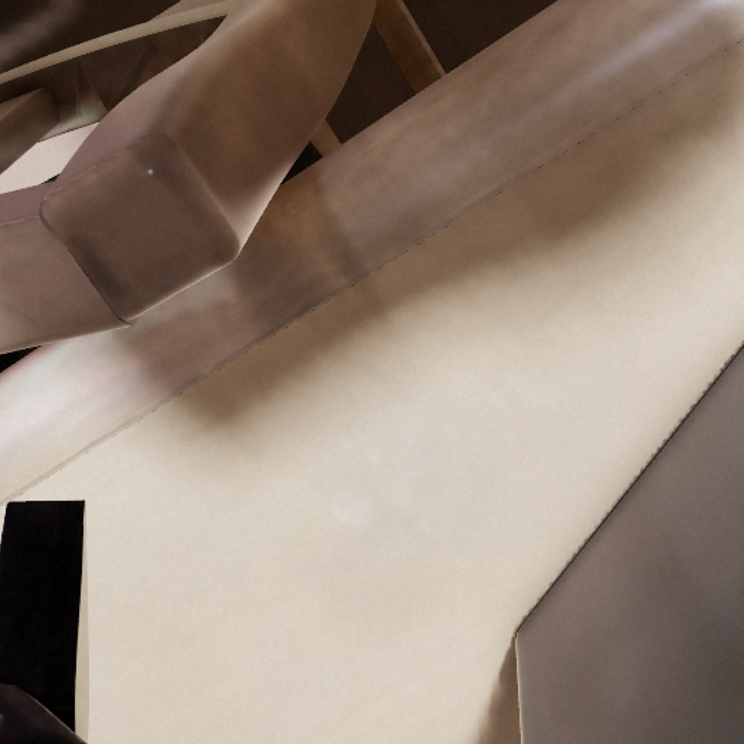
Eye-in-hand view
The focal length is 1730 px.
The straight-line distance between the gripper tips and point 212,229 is 178 mm.
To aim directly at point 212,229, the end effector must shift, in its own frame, down.
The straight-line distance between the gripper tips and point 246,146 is 231 mm.
